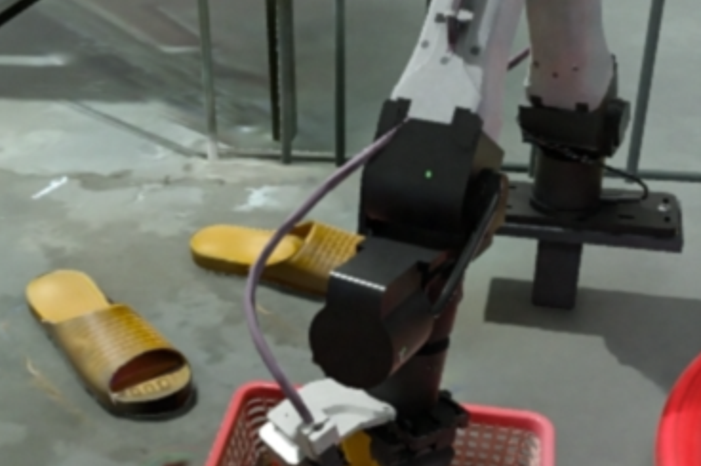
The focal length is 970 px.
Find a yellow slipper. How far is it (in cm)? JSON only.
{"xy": [115, 352], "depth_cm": 92.1}
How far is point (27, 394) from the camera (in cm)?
95.1
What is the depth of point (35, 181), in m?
1.338
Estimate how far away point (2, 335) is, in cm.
103.8
